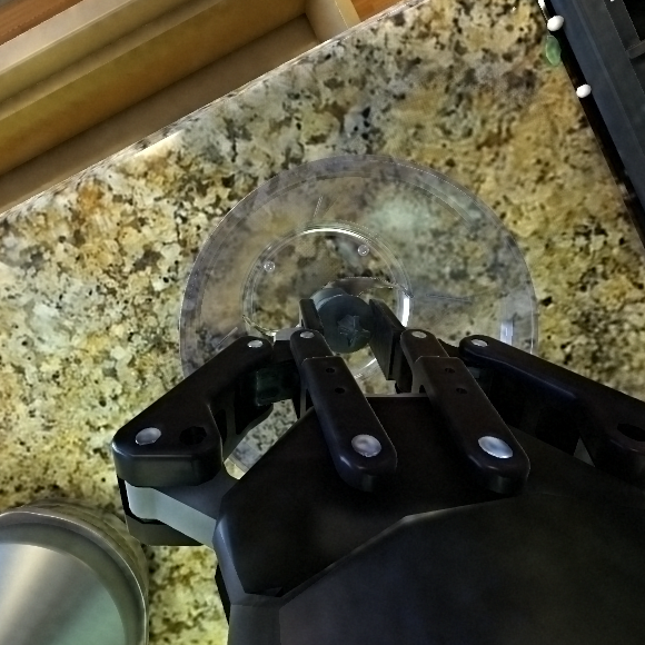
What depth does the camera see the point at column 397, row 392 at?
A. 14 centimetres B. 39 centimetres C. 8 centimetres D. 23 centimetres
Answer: A
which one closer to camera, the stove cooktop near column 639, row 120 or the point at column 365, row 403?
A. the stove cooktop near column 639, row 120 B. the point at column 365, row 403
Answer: B
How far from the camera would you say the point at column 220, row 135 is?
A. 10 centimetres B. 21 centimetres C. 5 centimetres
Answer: B
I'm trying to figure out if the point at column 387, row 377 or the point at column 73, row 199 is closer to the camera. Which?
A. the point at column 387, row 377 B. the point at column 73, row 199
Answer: A
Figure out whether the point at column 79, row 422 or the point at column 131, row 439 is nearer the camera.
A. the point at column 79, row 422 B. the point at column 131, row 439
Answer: B
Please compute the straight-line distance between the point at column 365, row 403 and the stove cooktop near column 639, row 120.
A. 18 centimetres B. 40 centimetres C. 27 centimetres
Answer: C
